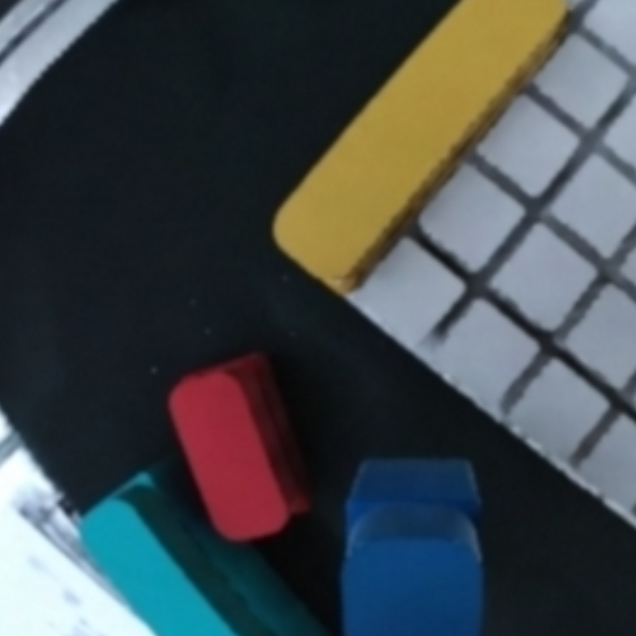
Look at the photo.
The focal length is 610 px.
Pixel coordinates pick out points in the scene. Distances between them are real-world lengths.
Distance from the spot at pixel column 559, row 435 to the spot at pixel column 608, row 76? Roughly is fine.
roughly 5 in

What's the depth of the spot at pixel column 222, row 302 in this frame? Roughly is fine.
Somewhere near 10 in.

What is the depth value of the spot at pixel column 341, row 341? Roughly is fine.
That's 10 in.

How far off is the spot at pixel column 559, row 435 from whoever took this picture? Roughly is fine.
Looks like 7 in.

